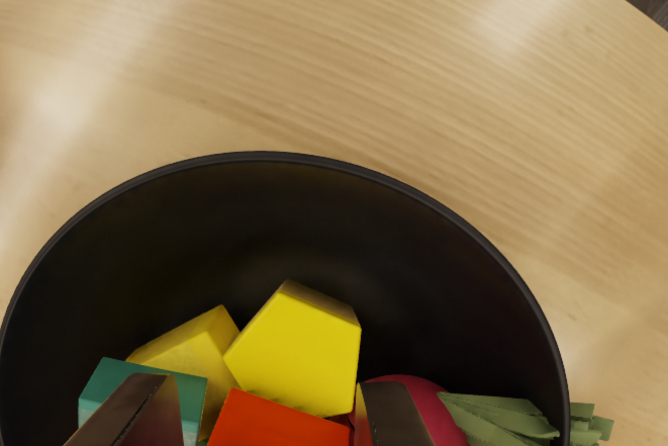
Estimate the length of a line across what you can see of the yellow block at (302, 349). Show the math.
True size: about 3.4 cm
Edges: (245, 325), (356, 373)
Apparent size = sqrt((356 - 245)^2 + (373 - 325)^2) = 121 px
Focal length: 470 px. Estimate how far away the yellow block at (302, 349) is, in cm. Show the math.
Distance from the camera = focal length * true size / apparent size = 470 * 3.4 / 121 = 13.2 cm
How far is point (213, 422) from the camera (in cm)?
14.4
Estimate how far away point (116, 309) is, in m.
0.156
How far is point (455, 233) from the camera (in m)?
0.108
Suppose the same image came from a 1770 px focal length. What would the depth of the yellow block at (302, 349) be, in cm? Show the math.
Distance from the camera = focal length * true size / apparent size = 1770 * 3.4 / 121 = 49.7 cm
